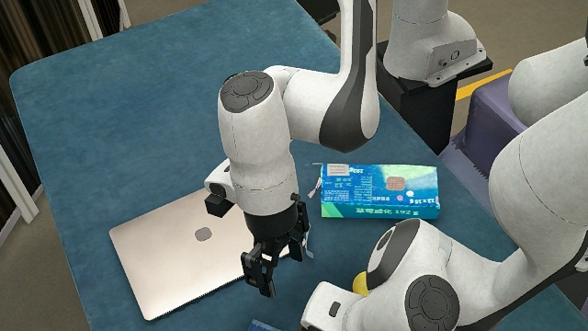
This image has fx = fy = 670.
How much extra distance from the camera does pixel (119,71) have compared with pixel (469,209)?
Answer:
33 cm.
How far away does pixel (482,226) sit from the point where this was shot?
Answer:
120 cm.
So how far away from us is pixel (453,193) in this picture?
Answer:
125 cm.
Can you measure pixel (469,154) to pixel (453,193)?
Answer:
27 cm.
Compute the depth of pixel (50,66) in camera coordinates.
Answer:
159 cm.
What's the camera depth reading for pixel (469,154)?
Answer:
150 cm.
